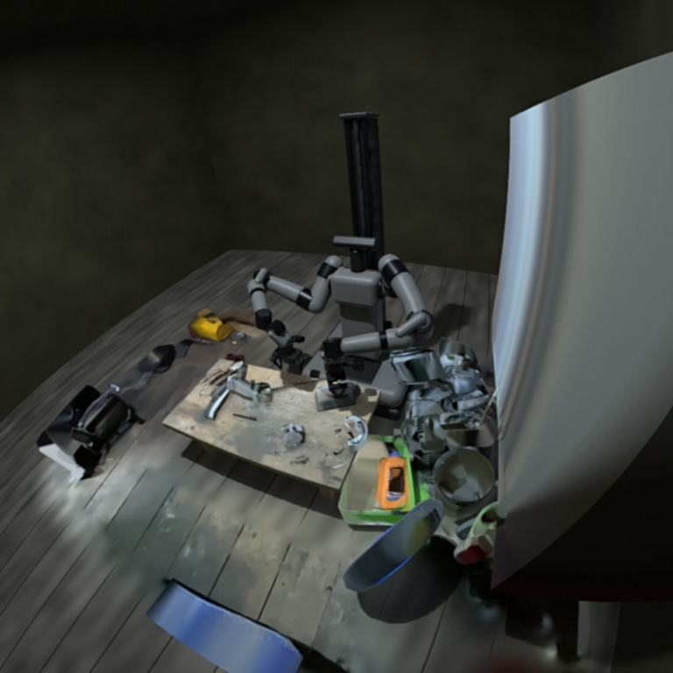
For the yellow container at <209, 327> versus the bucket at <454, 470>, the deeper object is the yellow container.
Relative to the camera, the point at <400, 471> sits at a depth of 1.19m.
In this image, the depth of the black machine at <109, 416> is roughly 1.37m.
